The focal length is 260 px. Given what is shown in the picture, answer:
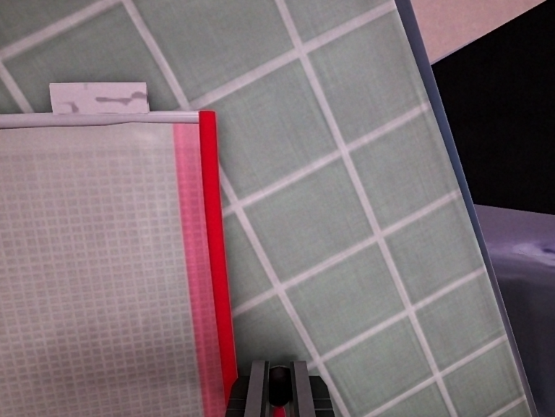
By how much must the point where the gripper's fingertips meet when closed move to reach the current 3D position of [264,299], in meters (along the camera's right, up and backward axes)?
(-0.006, 0.035, -0.007)

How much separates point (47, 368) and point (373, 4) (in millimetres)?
182

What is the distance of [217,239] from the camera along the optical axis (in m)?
0.10

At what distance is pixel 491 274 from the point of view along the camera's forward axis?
0.409 ft

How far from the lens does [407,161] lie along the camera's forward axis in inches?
4.31

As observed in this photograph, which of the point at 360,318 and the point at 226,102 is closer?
the point at 226,102

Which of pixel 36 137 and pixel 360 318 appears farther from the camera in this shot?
pixel 360 318

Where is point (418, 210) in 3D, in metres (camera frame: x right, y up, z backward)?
(0.061, -0.001, -0.113)

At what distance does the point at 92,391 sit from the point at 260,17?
15.2 cm

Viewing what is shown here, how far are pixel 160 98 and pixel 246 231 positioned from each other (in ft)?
0.19

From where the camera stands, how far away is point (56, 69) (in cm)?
8.8

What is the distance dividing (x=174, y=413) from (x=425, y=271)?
4.80 inches

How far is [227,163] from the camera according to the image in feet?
0.33

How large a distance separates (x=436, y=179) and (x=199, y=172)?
0.10 metres

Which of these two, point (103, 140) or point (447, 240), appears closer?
point (103, 140)

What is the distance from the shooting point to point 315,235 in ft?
0.35

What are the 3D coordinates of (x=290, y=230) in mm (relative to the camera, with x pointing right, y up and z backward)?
(5, -9, -107)

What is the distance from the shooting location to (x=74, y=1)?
0.09 meters

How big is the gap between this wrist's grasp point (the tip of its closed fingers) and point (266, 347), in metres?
0.02

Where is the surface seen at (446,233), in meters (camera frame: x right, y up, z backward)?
(0.076, -0.011, -0.117)

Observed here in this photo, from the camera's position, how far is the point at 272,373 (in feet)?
0.34

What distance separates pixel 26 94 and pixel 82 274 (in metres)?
0.06

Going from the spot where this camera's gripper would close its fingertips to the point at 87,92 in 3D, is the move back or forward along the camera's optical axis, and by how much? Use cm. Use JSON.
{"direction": "back", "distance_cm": 1.8}

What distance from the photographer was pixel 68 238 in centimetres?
9.1

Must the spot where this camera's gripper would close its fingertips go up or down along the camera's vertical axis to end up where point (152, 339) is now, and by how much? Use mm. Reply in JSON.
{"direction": "up", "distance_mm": 23}
